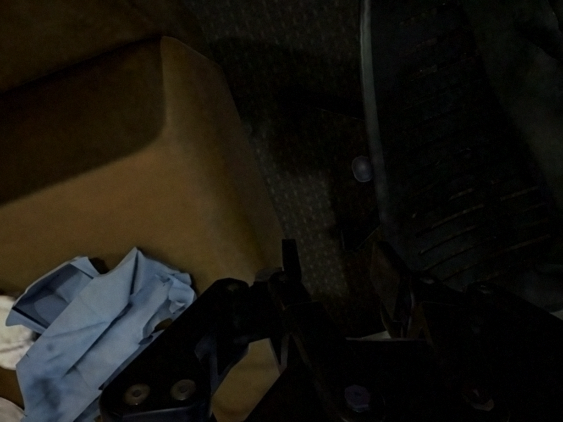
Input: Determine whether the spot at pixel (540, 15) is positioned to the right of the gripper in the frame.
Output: Yes
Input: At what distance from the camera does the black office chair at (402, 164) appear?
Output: I'd say 0.377 m.
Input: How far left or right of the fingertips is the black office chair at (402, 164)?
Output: That's 0.115 m to the right.
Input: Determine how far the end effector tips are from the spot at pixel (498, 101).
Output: roughly 0.335 m
